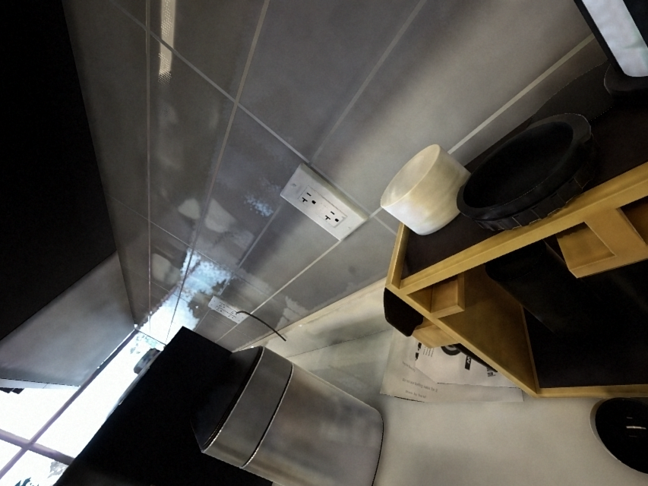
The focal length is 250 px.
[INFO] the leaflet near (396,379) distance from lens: 39.3 cm
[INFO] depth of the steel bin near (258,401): 30.1 cm
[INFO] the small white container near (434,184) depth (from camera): 17.0 cm
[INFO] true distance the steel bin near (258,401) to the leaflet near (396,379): 21.5 cm
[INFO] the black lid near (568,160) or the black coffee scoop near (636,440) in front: the black lid
